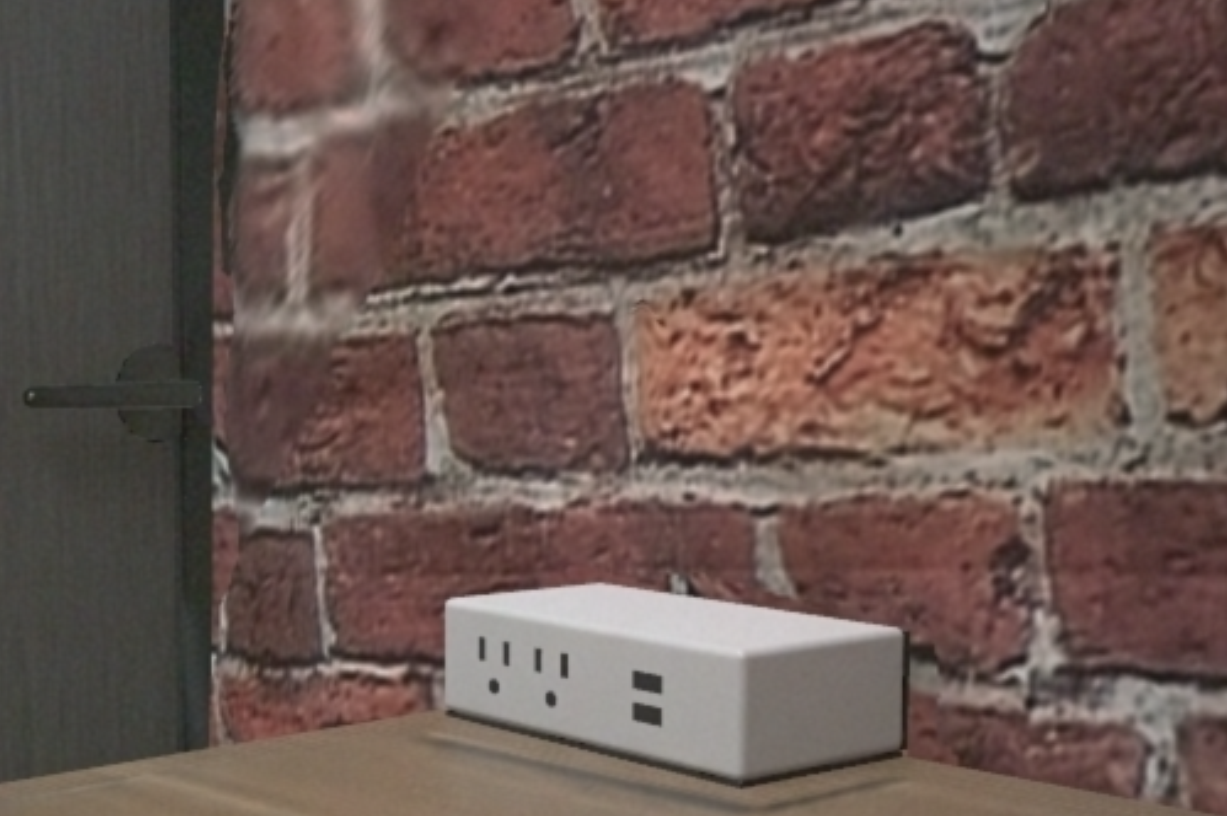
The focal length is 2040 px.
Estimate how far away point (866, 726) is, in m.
0.614
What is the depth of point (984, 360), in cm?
64.6
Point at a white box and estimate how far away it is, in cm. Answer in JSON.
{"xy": [839, 704], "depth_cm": 60.5}
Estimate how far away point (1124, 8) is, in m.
0.591
